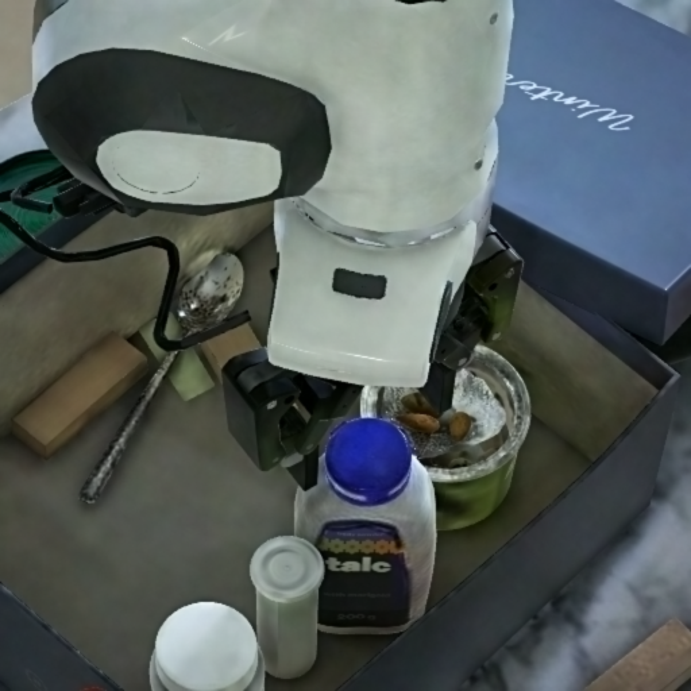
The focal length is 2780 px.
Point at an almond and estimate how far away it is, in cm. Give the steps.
Position in the image: (420, 420)
Opposite edges: (396, 420), (438, 424)
Apparent size = √((438 - 396)² + (424 - 420)²) = 42 px
Physical size ≈ 2.1 cm
Depth = focal length × physical size / apparent size = 2780 × 2.1 / 42 = 139.0 cm
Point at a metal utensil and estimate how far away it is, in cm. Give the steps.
Position in the image: (212, 284)
Opposite edges: (180, 323), (242, 266)
Apparent size = √((242 - 180)² + (323 - 266)²) = 84 px
Physical size ≈ 4.7 cm
Depth = focal length × physical size / apparent size = 2780 × 4.7 / 84 = 155.5 cm
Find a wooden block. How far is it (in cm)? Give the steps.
Position in the image: (107, 363)
Opposite edges: (25, 442), (134, 346)
Apparent size = √((134 - 25)² + (442 - 346)²) = 145 px
Physical size ≈ 7.8 cm
Depth = focal length × physical size / apparent size = 2780 × 7.8 / 145 = 149.5 cm
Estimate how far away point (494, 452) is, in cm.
140.3
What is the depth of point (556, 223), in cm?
136.8
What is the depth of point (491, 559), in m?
1.281
